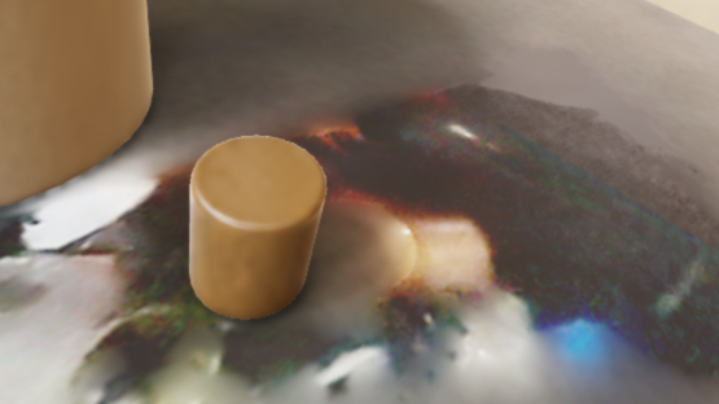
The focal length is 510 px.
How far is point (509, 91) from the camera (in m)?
0.726
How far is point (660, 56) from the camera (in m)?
0.991
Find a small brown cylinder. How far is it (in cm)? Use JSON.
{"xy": [258, 198], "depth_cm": 31.9}
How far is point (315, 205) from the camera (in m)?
0.329
